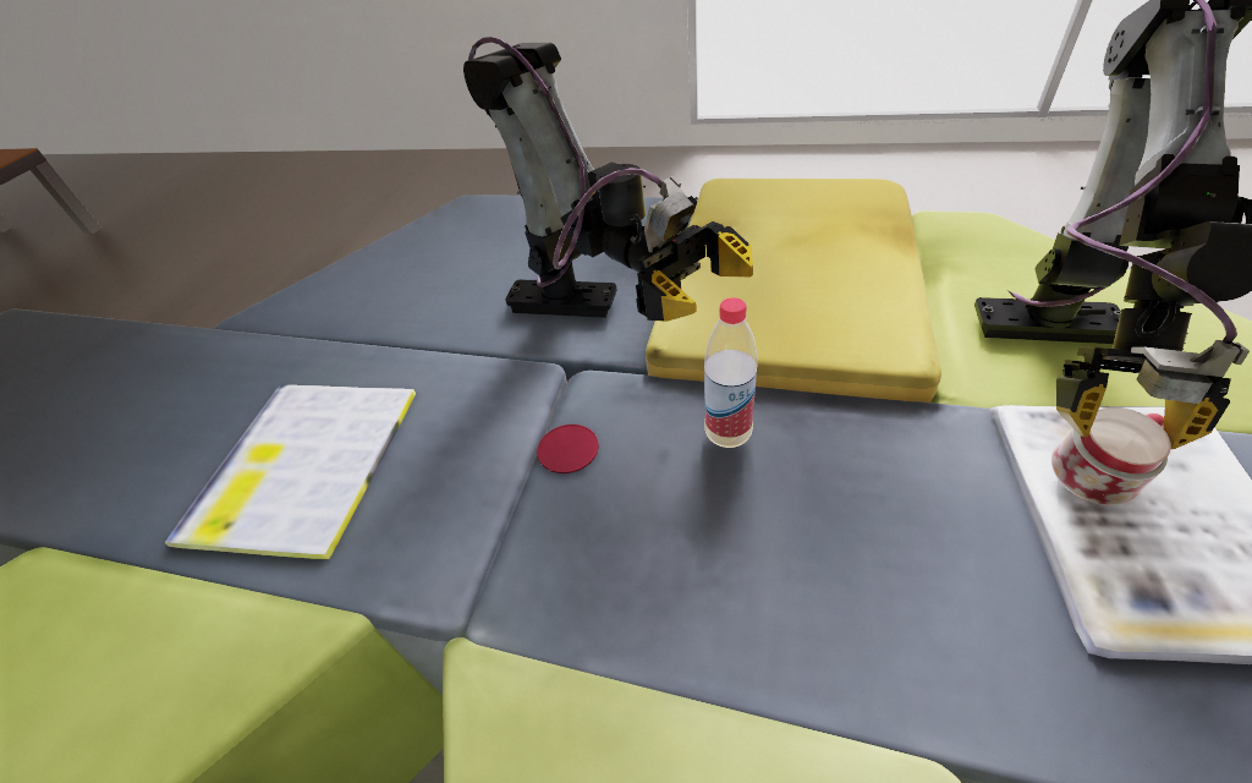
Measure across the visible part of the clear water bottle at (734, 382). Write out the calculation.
Real size ≈ 6.5 cm
Opposite edges: (704, 382), (755, 382)
Size in pixels = 755 - 704 = 51 px
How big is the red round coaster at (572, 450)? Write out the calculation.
Real size ≈ 9.0 cm
Opposite edges: (537, 449), (598, 449)
Size in pixels = 598 - 537 = 61 px
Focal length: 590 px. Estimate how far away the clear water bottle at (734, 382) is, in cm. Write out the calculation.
Depth = focal length × real size / size in pixels = 590 × 6.5 / 51 = 75.2 cm
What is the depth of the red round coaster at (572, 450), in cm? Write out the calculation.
Depth = focal length × real size / size in pixels = 590 × 9.0 / 61 = 87.0 cm
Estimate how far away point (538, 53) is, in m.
0.770
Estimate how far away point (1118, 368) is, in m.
0.654
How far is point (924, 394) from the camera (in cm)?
84.5
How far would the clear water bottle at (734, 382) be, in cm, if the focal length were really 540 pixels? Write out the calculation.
Depth = focal length × real size / size in pixels = 540 × 6.5 / 51 = 68.8 cm
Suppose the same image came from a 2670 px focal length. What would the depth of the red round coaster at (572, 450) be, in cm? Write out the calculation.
Depth = focal length × real size / size in pixels = 2670 × 9.0 / 61 = 393.9 cm
